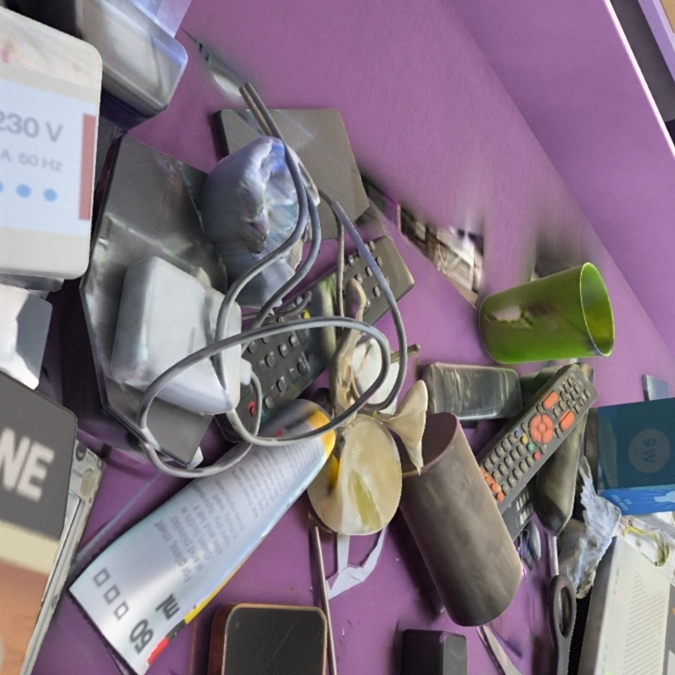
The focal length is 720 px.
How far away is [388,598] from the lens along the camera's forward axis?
431mm

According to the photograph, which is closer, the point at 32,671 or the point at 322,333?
the point at 32,671

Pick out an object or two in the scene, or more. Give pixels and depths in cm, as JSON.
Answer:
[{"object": "green cup", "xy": [582, 318], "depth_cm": 53.6}]

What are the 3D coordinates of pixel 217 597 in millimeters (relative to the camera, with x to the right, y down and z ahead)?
(-55, 119, 328)

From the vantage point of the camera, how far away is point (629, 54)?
0.692 metres

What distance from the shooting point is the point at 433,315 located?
1.767 ft

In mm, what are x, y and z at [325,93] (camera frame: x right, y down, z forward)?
(-8, -162, 475)

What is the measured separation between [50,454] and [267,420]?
0.184m

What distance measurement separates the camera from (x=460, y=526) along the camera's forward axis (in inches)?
16.92

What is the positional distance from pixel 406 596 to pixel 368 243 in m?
0.223

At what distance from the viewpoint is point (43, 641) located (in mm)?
261

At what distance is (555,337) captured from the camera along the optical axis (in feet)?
1.819

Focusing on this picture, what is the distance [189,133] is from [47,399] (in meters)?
0.227

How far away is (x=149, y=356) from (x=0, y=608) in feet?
0.371

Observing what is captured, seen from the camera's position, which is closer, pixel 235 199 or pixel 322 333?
pixel 235 199

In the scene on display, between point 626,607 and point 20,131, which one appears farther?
point 626,607

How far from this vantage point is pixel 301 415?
0.356 meters

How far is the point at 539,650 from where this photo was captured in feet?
1.900
